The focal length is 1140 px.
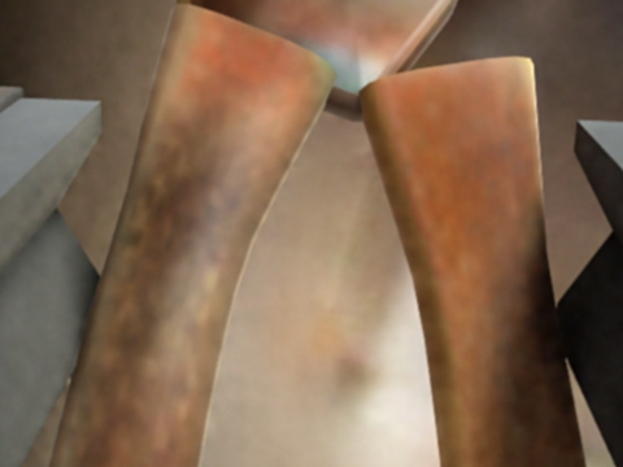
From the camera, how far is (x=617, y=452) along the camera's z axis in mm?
86

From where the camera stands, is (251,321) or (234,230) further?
(251,321)

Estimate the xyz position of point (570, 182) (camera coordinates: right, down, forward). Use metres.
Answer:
(0.051, -0.010, 0.225)

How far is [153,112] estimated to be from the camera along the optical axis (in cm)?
10.3

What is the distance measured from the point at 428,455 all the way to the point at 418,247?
0.414 ft

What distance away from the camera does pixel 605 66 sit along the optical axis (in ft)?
0.746

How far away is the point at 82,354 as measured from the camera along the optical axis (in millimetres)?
100

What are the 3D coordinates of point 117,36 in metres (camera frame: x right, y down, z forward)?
(-0.033, -0.034, 0.194)

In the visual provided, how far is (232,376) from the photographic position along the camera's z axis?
9.13 inches

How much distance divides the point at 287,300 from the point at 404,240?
4.97 inches

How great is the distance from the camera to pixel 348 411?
0.226 m

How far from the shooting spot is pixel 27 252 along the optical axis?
3.86 inches

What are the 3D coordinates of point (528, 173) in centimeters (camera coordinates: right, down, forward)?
(2.0, -0.5, 10.2)

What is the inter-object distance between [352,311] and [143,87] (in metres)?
0.061

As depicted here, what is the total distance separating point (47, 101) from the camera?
0.344ft

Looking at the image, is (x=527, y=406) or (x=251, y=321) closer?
(x=527, y=406)

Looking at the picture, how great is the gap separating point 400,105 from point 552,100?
0.132 m

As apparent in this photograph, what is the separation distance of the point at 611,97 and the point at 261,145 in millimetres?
142

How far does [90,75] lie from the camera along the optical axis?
0.616 ft

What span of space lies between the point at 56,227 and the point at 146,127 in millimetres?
13
